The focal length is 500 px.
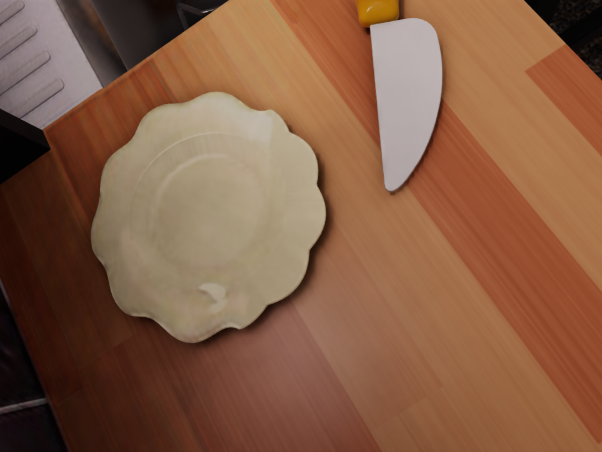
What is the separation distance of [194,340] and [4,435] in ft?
0.23

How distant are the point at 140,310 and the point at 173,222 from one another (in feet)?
0.12

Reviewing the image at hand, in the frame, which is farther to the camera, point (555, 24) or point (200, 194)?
point (555, 24)

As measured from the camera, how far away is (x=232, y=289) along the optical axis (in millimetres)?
184

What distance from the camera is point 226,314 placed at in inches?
7.15

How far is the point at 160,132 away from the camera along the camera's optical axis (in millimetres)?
205

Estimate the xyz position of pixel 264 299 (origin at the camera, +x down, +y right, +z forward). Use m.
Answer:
(0.027, -0.013, 0.179)

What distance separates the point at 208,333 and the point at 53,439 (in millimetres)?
72

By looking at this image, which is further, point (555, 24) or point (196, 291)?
point (555, 24)

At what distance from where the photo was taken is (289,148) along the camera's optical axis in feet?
0.63

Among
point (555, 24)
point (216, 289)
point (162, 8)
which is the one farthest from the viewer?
point (555, 24)

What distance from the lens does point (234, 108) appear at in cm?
20.0

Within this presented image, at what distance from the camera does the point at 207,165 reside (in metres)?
0.20

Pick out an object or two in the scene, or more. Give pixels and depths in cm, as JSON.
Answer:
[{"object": "plate", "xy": [167, 227], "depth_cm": 20.0}, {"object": "knife", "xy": [413, 103], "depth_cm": 18.7}]

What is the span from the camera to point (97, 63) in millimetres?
245

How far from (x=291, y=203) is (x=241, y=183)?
24 millimetres

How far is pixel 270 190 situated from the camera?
7.61 inches

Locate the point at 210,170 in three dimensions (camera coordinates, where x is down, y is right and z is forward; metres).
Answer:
(-0.022, -0.036, 0.202)
